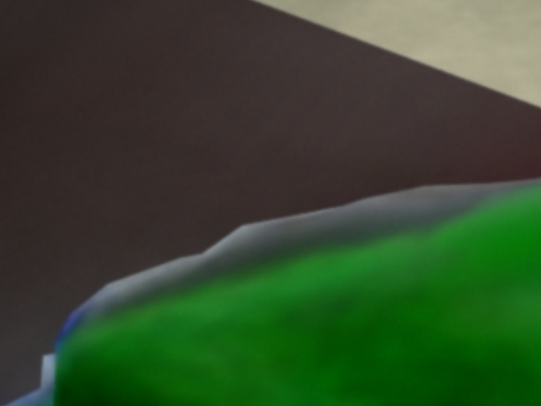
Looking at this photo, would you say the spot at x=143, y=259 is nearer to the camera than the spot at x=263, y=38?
Yes.
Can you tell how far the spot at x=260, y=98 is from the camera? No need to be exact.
Approx. 0.58m.
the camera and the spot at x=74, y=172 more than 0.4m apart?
Yes.
